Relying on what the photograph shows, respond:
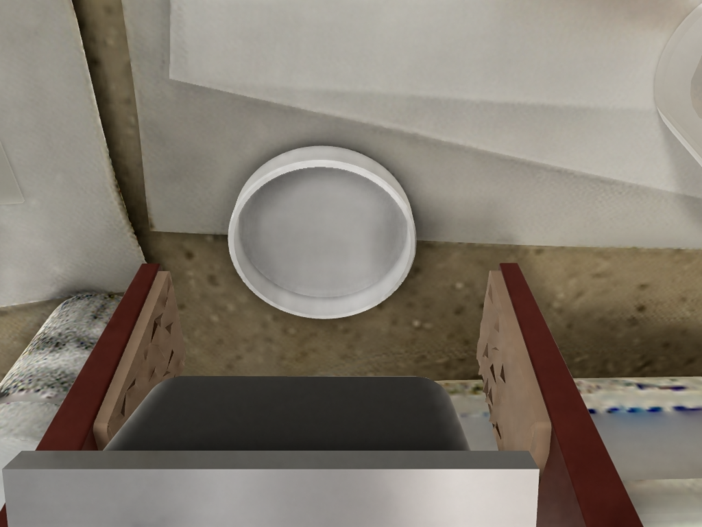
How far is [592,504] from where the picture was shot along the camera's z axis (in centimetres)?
8.0

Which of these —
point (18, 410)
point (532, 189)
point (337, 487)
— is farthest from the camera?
point (532, 189)

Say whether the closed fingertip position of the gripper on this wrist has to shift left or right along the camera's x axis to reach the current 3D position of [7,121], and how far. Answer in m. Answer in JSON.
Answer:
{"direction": "left", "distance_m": 0.071}

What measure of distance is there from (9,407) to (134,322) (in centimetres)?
4.3

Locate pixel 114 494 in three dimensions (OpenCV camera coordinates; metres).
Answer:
(-0.012, 0.012, 0.033)

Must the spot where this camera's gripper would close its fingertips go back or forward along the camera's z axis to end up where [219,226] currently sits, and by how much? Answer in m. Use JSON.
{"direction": "forward", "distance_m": 0.026}

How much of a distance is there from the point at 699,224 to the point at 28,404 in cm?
15.8

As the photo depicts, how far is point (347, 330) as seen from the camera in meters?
0.18

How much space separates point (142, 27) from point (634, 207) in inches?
4.68

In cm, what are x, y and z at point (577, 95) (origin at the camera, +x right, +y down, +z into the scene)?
(4.9, -3.6, 13.9)

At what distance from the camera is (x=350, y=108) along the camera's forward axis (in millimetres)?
140

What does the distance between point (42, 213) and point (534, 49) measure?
0.12m

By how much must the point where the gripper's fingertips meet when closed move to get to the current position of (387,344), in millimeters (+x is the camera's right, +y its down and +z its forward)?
(14, 13, 53)

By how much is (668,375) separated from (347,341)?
95mm

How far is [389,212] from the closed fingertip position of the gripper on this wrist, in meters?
0.04

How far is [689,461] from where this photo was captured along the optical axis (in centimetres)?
14.8

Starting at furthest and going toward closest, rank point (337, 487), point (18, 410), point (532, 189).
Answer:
point (532, 189) > point (18, 410) > point (337, 487)

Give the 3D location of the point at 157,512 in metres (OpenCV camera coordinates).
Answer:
(-0.010, 0.013, 0.033)

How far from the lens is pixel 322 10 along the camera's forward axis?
5.07 inches

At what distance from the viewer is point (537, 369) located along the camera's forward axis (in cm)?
9.9

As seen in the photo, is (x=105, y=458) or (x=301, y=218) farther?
(x=301, y=218)

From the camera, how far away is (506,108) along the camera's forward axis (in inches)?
5.53

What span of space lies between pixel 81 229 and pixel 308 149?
2.38 inches

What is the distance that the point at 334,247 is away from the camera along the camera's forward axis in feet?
0.52

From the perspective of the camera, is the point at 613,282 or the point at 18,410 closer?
the point at 18,410

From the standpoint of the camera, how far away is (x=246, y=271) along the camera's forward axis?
15.6 centimetres
